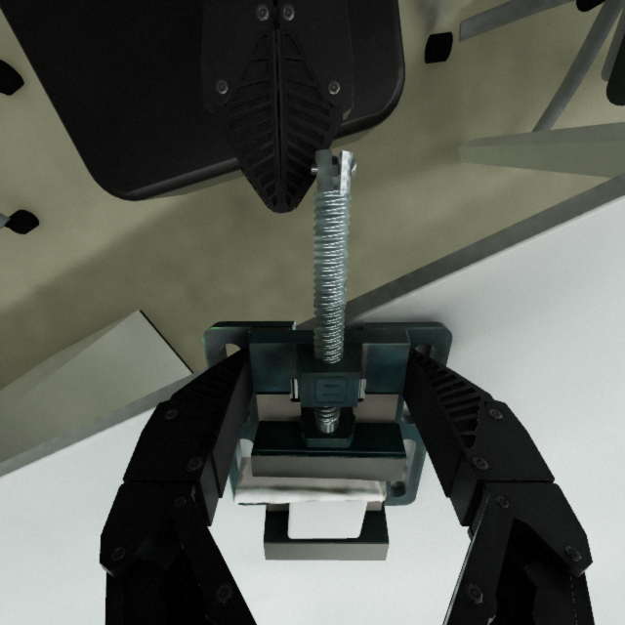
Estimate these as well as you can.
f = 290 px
- Depth estimate for the chair located at (23, 220), please.
(A) 31.9 inches
(B) 50.0 inches
(C) 78.4 inches
(D) 122.9 inches
- (A)
- Give me the depth of the bench vise located at (354, 442).
(A) 3.6 inches
(B) 5.9 inches
- (B)
- What's the depth of pixel (589, 292) in this frame?
(A) 6.2 inches
(B) 11.7 inches
- (A)
